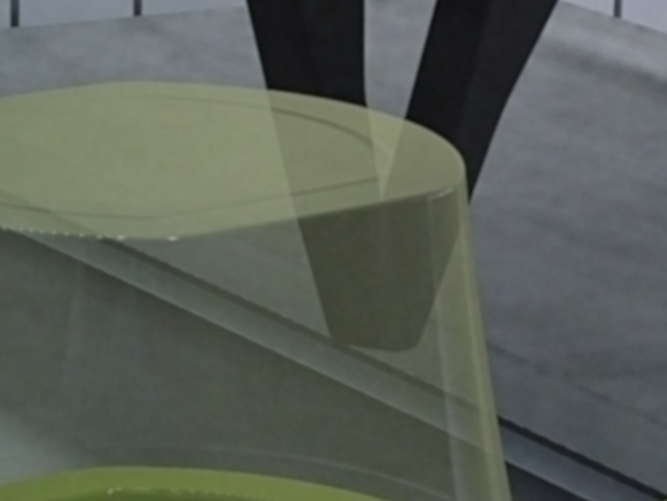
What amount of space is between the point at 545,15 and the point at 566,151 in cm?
17.1

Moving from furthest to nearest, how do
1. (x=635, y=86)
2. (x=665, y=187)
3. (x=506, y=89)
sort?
(x=635, y=86), (x=665, y=187), (x=506, y=89)

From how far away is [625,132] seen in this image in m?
0.753

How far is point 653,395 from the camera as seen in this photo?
0.603 m

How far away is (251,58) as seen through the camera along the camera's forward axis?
31.59 inches

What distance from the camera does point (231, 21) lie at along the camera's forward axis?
2.737ft

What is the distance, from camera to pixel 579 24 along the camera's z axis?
839mm

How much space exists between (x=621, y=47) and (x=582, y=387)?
22.1 cm

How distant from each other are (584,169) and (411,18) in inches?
4.72

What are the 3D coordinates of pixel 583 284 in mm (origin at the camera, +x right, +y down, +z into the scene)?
(35, 5, 657)

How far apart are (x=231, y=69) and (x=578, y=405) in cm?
19.8

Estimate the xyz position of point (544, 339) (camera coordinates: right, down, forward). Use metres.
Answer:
(0.028, 0.012, 0.628)

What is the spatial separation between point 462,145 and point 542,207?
0.433 ft

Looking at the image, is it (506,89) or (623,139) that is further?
(623,139)

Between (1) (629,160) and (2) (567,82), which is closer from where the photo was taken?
(1) (629,160)

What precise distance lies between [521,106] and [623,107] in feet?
0.056

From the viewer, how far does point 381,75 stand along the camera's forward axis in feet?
2.596

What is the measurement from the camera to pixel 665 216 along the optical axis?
698 mm

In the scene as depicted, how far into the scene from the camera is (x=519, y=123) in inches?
29.82

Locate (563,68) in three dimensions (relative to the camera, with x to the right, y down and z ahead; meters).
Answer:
(0.039, -0.031, 0.801)

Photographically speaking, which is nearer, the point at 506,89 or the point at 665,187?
the point at 506,89

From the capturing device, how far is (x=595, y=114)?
0.766 meters

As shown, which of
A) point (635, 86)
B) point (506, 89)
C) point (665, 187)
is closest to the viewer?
point (506, 89)
